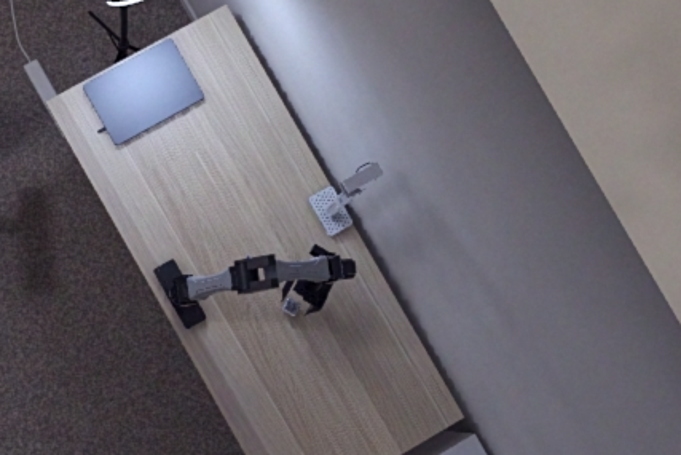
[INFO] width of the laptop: 0.21 metres
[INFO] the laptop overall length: 0.30 metres
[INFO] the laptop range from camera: 4.00 metres
